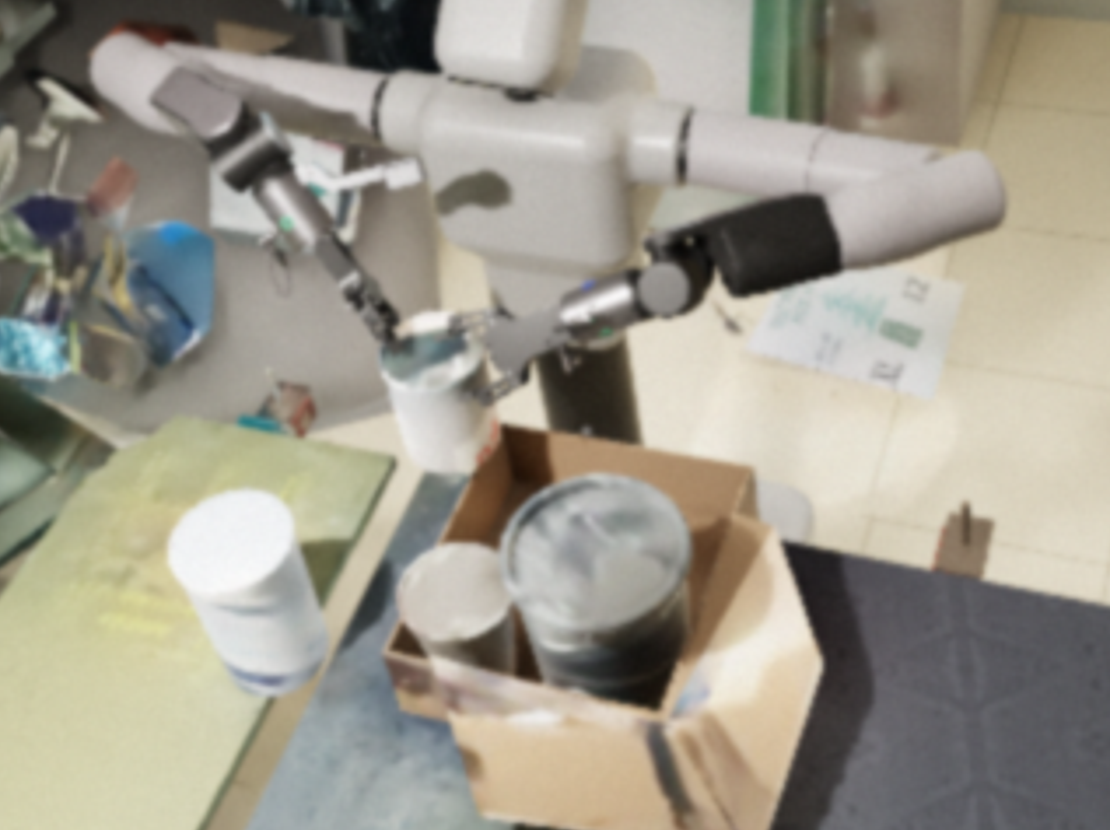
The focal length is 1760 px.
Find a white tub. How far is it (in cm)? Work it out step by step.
Pixel: (232, 583)
Endpoints: (216, 498), (281, 693)
Size in the image = √((281 − 216)² + (693 − 498)²) = 206 px
Physical size ≈ 23.4 cm
Depth = focal length × physical size ÷ size in the image = 1760 × 23.4 ÷ 206 = 199.9 cm
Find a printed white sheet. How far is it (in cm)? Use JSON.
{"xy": [887, 302], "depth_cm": 346.0}
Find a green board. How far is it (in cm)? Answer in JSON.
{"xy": [78, 744], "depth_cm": 195.3}
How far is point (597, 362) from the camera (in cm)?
229.3
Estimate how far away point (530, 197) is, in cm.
205.3
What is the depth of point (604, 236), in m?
2.06
